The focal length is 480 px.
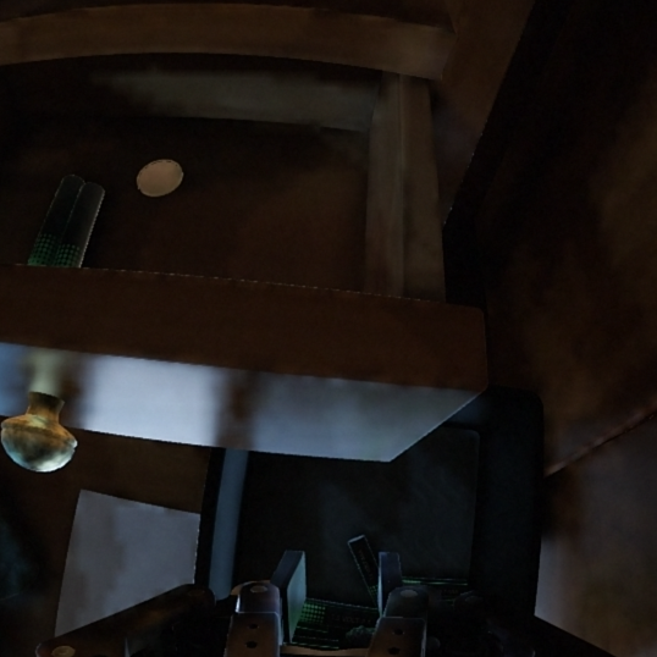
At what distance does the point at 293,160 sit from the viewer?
190mm

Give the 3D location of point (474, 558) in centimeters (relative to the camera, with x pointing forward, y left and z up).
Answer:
(25.2, -8.6, -13.8)

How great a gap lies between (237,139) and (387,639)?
0.190 meters

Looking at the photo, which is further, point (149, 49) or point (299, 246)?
point (299, 246)

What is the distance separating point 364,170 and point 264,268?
2.47 inches

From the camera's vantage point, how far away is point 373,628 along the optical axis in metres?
0.221

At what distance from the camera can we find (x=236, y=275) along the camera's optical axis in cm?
16.5

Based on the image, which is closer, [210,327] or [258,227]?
[210,327]

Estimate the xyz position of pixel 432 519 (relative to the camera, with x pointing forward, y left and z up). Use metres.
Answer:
(0.261, -0.061, -0.113)

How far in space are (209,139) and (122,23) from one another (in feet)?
0.266

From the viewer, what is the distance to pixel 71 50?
0.387 feet

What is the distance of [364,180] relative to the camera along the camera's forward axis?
0.619 feet

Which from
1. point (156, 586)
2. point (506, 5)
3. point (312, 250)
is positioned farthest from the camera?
point (156, 586)

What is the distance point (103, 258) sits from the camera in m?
0.163

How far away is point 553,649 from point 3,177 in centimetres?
26.4

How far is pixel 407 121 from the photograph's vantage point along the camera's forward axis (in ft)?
0.384

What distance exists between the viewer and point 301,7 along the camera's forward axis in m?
0.109

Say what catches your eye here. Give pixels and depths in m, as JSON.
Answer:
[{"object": "battery", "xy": [358, 546], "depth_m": 0.244}, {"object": "beige oval disc", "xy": [165, 182], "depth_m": 0.178}]
